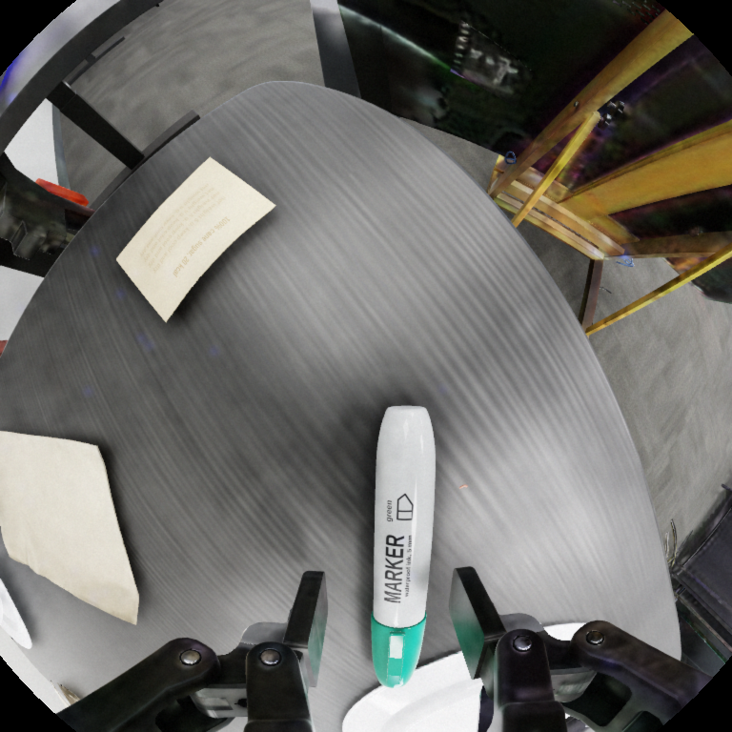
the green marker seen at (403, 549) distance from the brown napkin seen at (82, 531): 17.3 cm
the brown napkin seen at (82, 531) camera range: 11.1 cm
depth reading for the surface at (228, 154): 11.6 cm
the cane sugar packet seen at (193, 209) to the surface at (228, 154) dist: 3.5 cm
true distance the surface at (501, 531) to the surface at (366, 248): 12.5 cm
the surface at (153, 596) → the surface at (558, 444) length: 21.0 cm
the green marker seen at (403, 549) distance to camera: 9.4 cm
